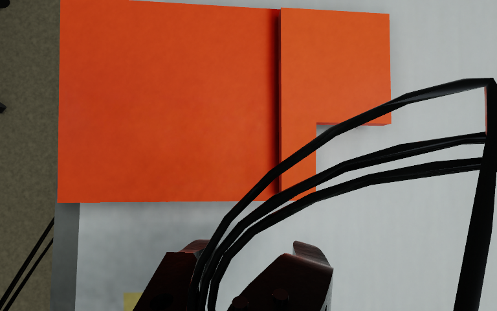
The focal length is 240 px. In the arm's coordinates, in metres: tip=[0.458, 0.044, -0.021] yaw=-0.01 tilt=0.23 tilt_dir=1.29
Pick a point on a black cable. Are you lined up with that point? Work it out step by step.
Black cable: at (21, 287)
Spot straight below the gripper: (247, 224)
Offset right in the picture ≈ -0.244 m
Offset up in the picture ≈ -0.102 m
Picture right, in the arm's axes = (cos(yaw), sin(yaw)) = (cos(-0.01), sin(-0.01)) = (1.000, -0.010)
Picture up, in the arm's axes = (-sin(yaw), cos(yaw)) = (0.010, 1.000)
Move = offset right * picture right + offset up * picture up = -0.244 * (1.000, -0.010) + (-0.102) * (0.010, 1.000) = (-0.245, -0.100) m
New position = tip + move = (0.458, 0.044) + (-0.245, -0.100) = (0.213, -0.056) m
Length of the move = sqrt((-0.245)^2 + (-0.100)^2) = 0.265 m
Lined up (within 0.02 m)? 0.265 >= 0.02, so no
